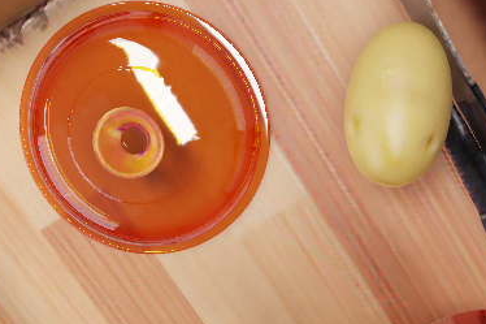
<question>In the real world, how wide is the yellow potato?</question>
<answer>0.032m</answer>
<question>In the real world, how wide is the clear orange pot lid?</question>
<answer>0.085m</answer>
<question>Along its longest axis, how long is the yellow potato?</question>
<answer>0.049m</answer>
